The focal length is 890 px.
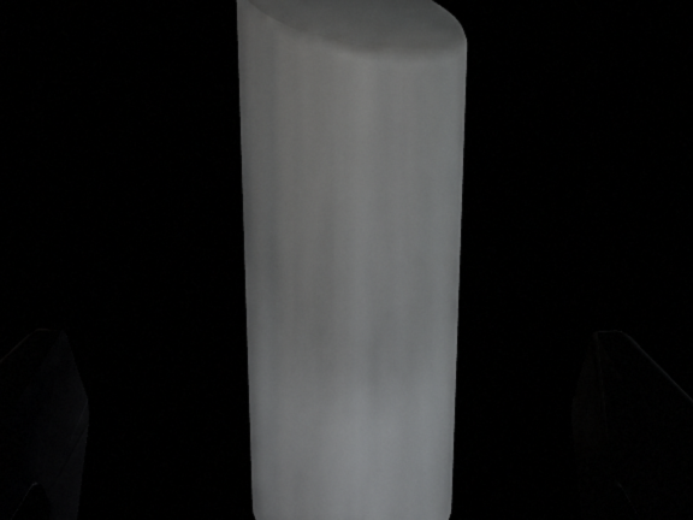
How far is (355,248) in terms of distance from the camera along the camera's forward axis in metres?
0.12

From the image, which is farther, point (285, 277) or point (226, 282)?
point (226, 282)

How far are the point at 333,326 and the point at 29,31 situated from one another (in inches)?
2.87

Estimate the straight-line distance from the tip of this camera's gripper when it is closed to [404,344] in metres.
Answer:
0.04

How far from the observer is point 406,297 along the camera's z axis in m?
0.13

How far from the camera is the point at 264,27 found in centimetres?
12.1

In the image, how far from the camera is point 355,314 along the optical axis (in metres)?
0.13

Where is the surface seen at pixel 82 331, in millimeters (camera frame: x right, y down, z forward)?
(-48, 13, 162)

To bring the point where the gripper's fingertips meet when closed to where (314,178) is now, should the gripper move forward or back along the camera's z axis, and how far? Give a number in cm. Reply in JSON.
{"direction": "forward", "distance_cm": 2.8}

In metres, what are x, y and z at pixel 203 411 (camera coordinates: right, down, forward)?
(-0.027, 0.028, 0.166)

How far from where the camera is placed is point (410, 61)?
0.12 metres

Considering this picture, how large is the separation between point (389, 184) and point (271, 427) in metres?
0.04

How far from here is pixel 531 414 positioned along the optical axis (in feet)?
0.55

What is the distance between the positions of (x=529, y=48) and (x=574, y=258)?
0.04 metres

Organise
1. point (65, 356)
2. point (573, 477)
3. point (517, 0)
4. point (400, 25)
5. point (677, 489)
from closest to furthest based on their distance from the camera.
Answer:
point (677, 489) → point (65, 356) → point (400, 25) → point (517, 0) → point (573, 477)

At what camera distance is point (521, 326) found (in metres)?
0.16

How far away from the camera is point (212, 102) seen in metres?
0.15

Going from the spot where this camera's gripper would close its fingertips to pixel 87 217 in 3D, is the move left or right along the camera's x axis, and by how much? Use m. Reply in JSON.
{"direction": "left", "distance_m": 0.044}

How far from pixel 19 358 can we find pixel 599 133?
0.350 feet

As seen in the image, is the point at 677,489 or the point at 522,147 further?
the point at 522,147

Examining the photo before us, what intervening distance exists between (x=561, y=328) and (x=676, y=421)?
9.0cm

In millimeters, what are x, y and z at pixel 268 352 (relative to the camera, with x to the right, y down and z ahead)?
(-12, 14, 134)

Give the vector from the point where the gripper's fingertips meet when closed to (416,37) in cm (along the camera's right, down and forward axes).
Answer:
(1.2, -4.2, 2.9)

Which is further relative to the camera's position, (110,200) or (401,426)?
(110,200)

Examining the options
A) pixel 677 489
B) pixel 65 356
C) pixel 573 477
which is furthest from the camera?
pixel 573 477

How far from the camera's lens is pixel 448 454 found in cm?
14.3
